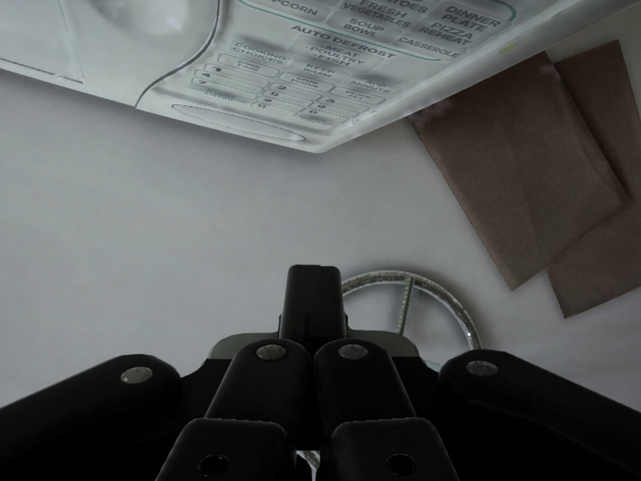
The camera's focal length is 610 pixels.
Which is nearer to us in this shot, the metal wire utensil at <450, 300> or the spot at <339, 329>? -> the spot at <339, 329>
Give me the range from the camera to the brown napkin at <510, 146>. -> 388 mm
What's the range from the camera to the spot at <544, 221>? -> 395 mm
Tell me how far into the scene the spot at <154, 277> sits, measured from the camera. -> 329 mm
